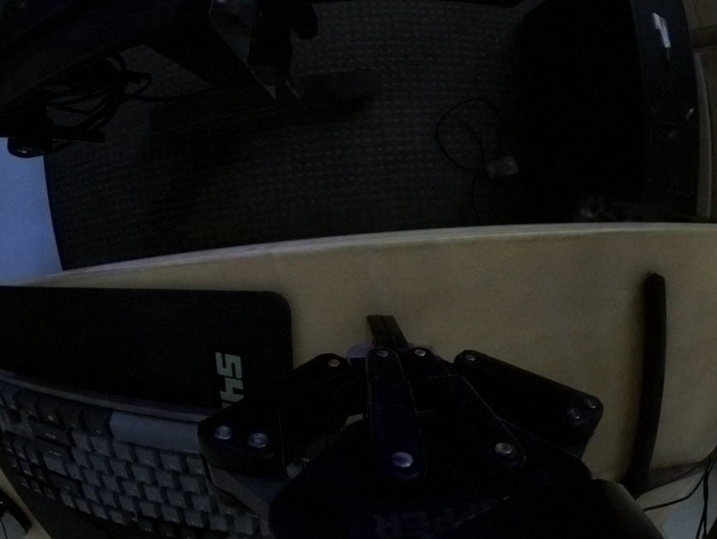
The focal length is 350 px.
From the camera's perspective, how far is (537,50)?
76.3 cm

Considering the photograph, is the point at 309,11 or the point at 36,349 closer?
the point at 36,349

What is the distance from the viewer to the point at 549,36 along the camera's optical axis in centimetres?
68.8

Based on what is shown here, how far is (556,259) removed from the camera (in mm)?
191

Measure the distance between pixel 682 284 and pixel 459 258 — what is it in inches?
8.75

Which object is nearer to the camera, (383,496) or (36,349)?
(383,496)

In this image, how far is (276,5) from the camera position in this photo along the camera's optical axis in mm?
172

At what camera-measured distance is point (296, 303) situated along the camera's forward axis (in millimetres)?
186

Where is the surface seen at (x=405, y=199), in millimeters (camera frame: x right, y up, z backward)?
(129, 189, -932)

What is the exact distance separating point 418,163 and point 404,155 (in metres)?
0.046

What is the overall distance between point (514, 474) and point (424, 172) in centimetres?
91.5

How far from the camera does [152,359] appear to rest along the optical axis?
0.608 feet

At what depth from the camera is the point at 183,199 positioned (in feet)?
2.889

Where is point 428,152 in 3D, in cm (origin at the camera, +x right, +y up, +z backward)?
(19.1, 31.6, -90.1)

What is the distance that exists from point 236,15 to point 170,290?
0.152m

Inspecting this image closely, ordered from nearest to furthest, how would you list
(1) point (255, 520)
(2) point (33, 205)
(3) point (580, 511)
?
(3) point (580, 511)
(1) point (255, 520)
(2) point (33, 205)

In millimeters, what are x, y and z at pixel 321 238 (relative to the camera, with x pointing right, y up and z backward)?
(-21, 18, -199)

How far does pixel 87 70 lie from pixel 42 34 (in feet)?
0.349

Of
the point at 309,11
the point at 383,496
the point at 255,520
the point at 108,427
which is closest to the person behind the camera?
the point at 383,496

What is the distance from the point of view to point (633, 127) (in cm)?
49.0

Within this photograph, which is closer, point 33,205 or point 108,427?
point 108,427

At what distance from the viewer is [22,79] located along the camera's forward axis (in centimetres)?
15.0

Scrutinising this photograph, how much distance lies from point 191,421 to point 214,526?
0.288 feet
